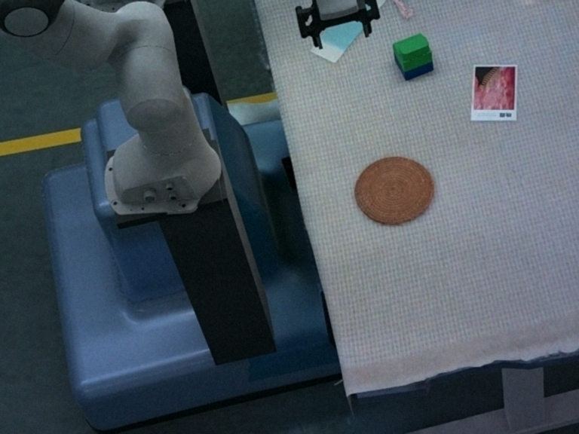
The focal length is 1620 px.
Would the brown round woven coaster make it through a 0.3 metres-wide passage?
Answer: Yes
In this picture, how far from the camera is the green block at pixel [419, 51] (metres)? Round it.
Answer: 3.3 metres
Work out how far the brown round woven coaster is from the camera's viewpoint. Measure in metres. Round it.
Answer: 3.2 metres
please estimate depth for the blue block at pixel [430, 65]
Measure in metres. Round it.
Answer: 3.4 metres
